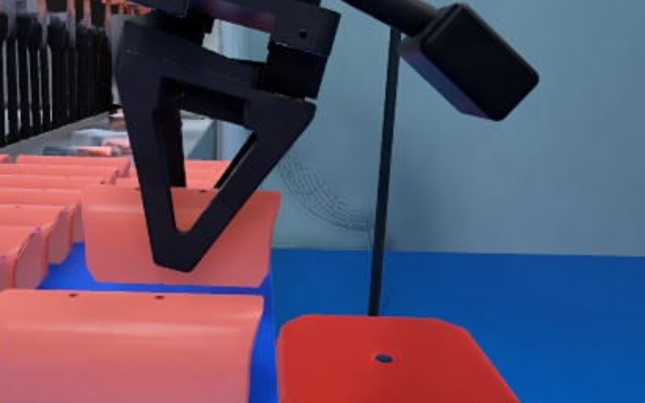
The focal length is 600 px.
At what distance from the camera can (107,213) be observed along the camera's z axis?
218 millimetres

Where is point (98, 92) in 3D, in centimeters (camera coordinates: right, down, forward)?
(-41.1, -20.0, 106.3)

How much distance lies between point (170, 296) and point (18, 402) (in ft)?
0.160

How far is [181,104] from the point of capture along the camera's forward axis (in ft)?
0.649

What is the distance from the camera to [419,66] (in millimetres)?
238

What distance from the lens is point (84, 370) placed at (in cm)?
16.1

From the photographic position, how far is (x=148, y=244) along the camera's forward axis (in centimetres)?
22.1

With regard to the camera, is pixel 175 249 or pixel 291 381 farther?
pixel 291 381

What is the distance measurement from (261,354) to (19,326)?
83 millimetres

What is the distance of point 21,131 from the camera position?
72.2cm

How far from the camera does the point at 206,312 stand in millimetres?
170

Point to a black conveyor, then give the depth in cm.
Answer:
(27, 27), 69.1 cm

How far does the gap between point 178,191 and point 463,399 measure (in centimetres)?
63.1

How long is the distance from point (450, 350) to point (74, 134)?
589 millimetres

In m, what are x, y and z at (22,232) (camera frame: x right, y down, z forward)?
(-0.118, 0.012, 0.229)

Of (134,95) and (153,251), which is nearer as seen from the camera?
(134,95)

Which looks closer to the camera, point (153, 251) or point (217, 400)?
point (217, 400)

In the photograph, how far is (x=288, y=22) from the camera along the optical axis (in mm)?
175
